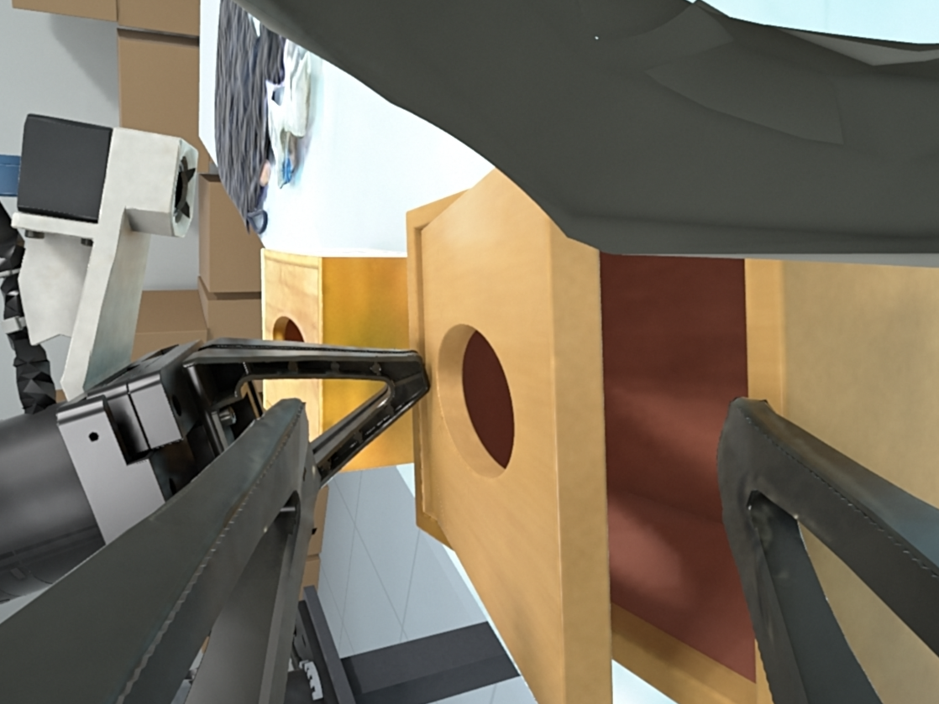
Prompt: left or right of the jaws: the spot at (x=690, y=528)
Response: right

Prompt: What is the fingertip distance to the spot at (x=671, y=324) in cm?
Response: 15.4

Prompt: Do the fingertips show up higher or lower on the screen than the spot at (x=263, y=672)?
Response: Higher

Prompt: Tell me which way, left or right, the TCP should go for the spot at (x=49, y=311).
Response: left

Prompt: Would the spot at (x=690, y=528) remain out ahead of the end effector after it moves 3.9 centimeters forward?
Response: Yes

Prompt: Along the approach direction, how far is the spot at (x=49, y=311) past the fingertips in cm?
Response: 10.3

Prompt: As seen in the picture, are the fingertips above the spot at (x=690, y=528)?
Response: Yes

